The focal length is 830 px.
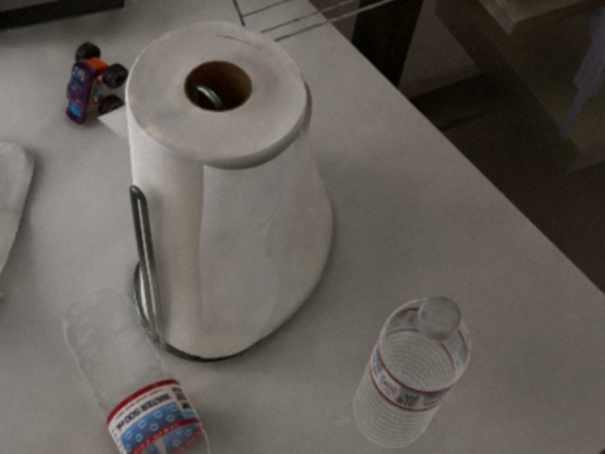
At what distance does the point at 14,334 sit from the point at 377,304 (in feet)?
1.061

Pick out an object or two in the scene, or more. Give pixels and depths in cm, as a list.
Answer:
- water bottle (408,368): 57.7 cm
- white paper towel roll (221,222): 54.2 cm
- paper towel holder (151,330): 71.7 cm
- toy monster truck (88,84): 81.1 cm

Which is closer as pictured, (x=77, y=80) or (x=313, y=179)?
(x=313, y=179)

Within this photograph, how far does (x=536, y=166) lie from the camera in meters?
1.843

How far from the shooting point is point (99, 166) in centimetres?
82.9

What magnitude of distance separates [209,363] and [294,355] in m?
0.075

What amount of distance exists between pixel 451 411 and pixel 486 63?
111.9 centimetres

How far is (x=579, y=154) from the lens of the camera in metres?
1.546

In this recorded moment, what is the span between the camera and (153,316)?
0.695m

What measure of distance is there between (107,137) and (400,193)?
1.001 ft

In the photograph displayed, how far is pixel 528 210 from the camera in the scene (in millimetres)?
1776

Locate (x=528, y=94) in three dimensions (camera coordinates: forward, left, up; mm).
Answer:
(1611, -440, 257)

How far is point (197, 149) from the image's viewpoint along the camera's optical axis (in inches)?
19.59

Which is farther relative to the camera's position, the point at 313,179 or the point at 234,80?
the point at 313,179

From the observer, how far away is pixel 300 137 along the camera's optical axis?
0.517 m

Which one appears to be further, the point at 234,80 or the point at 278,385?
the point at 278,385

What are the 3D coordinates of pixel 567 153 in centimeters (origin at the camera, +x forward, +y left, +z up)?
(156.8, -50.0, 13.9)

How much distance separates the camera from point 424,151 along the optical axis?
880 mm
